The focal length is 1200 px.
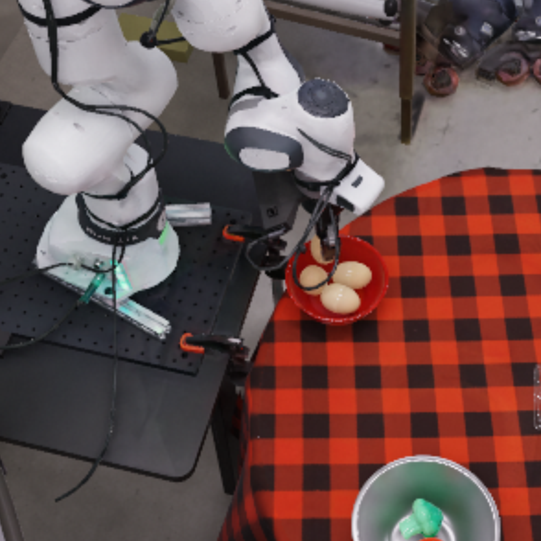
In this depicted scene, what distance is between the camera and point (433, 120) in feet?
10.071

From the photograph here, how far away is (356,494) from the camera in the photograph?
5.707 ft

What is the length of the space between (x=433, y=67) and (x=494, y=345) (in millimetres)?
1441

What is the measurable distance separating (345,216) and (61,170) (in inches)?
56.50

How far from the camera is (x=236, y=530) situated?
72.67 inches

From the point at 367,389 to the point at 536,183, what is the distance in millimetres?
493

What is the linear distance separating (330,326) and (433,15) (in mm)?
1473

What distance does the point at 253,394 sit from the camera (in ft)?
6.016

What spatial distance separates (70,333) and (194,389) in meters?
0.215

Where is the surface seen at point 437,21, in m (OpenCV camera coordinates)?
(0.439, -0.657, 3.100)

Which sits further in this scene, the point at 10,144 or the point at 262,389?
the point at 10,144

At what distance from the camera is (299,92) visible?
1590 mm

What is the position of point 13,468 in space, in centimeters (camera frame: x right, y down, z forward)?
(-54.0, 41.5, 259.8)

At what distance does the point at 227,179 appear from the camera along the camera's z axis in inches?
80.19

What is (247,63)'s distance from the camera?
1.665 metres

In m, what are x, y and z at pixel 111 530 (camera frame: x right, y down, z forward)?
(-0.323, 0.529, 2.512)

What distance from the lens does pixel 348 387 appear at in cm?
183.3

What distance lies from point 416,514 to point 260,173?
528 mm

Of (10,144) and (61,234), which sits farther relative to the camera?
(10,144)

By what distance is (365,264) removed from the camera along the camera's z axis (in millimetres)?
1926
